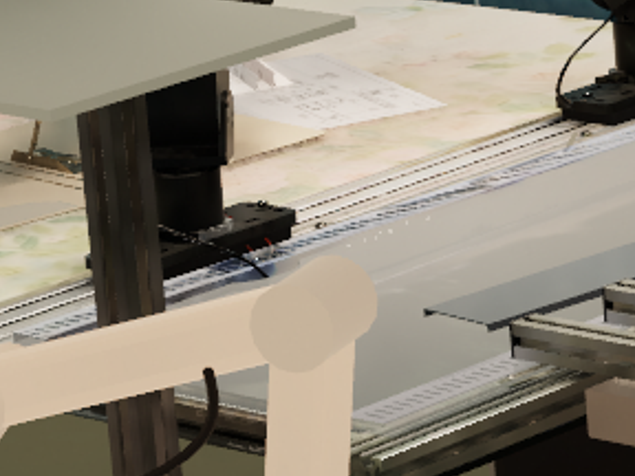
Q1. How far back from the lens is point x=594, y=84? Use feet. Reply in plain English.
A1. The estimated depth of point x=594, y=84 from the camera is 15.1 feet.

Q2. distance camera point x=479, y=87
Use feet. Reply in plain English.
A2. Looking through the camera, point x=479, y=87 is about 15.5 feet away.

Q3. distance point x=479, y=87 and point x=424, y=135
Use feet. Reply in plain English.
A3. A straight line from point x=479, y=87 to point x=424, y=135 would be 0.6 feet long.

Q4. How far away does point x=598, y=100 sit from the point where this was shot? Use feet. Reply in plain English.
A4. The range from the camera to point x=598, y=100 is 14.9 feet.

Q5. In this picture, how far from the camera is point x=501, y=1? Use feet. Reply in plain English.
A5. From where the picture was taken, point x=501, y=1 is about 16.9 feet away.

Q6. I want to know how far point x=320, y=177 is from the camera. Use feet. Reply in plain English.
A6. By my estimate, point x=320, y=177 is 14.6 feet from the camera.

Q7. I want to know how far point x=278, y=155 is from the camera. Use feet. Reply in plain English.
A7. The estimated depth of point x=278, y=155 from the camera is 14.9 feet.

